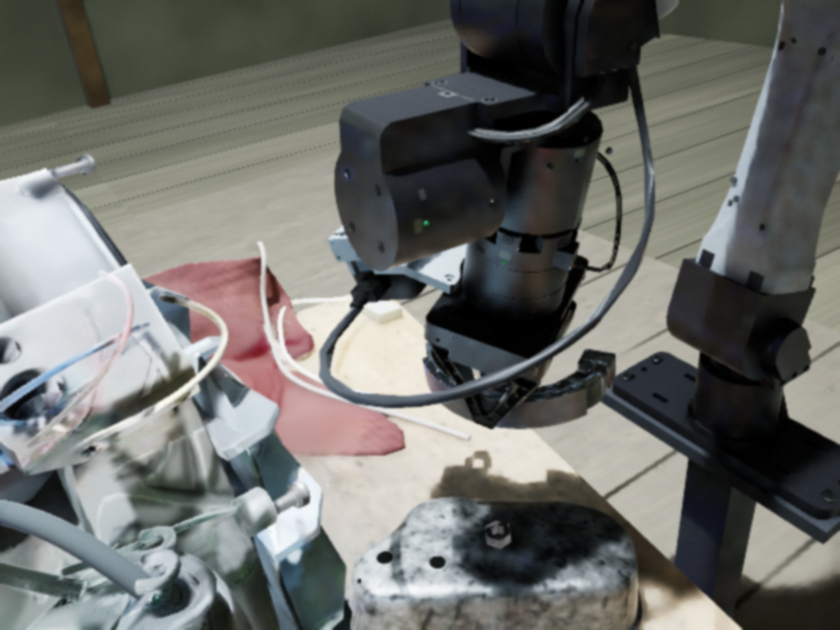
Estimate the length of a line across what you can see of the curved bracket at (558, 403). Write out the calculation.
True span ≈ 7.4 cm
Opposite edges: (526, 429), (615, 358)
Span in pixels = √((615 − 526)² + (429 − 358)²) = 114 px
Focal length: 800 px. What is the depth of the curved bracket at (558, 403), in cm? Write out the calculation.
Distance = focal length × true span / span in pixels = 800 × 7.4 / 114 = 51.9 cm
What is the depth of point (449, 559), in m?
0.48
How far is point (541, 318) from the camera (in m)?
0.43
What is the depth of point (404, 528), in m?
0.51
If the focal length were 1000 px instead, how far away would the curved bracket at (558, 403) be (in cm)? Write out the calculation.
Distance = focal length × true span / span in pixels = 1000 × 7.4 / 114 = 64.9 cm
